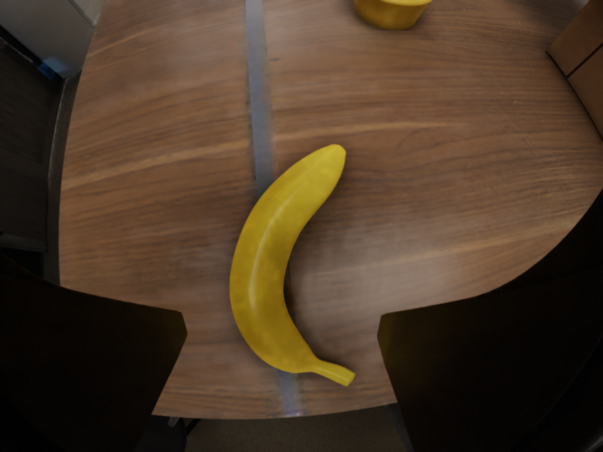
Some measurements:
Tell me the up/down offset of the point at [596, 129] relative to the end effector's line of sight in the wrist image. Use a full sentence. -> According to the wrist camera, the point at [596, 129] sits relative to the claw's center line at 9.2 centimeters up.
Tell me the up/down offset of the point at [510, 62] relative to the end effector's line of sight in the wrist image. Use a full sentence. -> According to the wrist camera, the point at [510, 62] sits relative to the claw's center line at 14.2 centimeters up.
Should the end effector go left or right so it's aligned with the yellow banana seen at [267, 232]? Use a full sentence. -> In this image, the yellow banana seen at [267, 232] sits on the gripper's left.
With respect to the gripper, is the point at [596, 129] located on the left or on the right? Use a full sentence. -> In this image, the point at [596, 129] sits on the gripper's right.
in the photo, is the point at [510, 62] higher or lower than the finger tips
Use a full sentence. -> In the photo, the point at [510, 62] appears higher than the finger tips.
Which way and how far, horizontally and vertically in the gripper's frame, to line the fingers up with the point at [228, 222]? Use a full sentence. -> The sideways and vertical offset from the gripper's axis to the point at [228, 222] is 4.8 centimeters left and 1.1 centimeters down.
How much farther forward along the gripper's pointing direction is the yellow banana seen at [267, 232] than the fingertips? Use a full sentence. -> The axial distance from the jaws to the yellow banana seen at [267, 232] is 8.8 centimeters.
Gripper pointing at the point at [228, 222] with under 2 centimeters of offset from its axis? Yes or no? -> no
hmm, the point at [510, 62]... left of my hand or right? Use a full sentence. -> To grasp the point at [510, 62], the jaws have to slide right.
